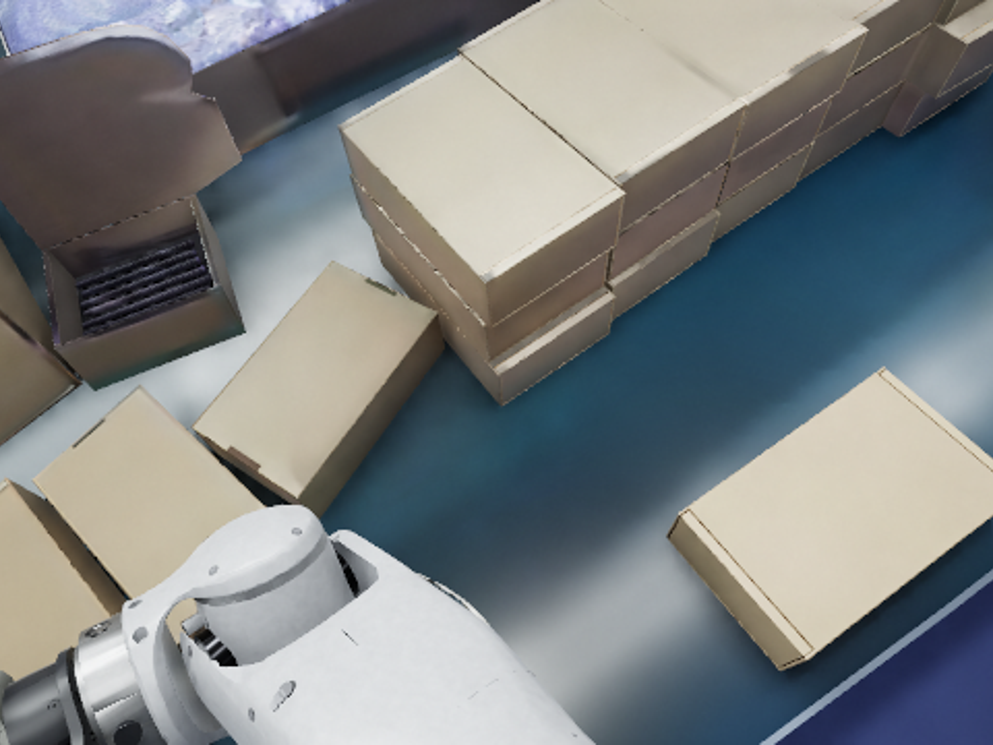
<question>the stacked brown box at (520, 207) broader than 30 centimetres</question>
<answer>No.</answer>
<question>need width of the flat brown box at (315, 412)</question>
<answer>12.4 centimetres.</answer>
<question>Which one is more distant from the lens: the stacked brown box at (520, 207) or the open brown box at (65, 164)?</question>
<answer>The open brown box.</answer>
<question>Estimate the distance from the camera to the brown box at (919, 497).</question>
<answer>47.5 centimetres.</answer>
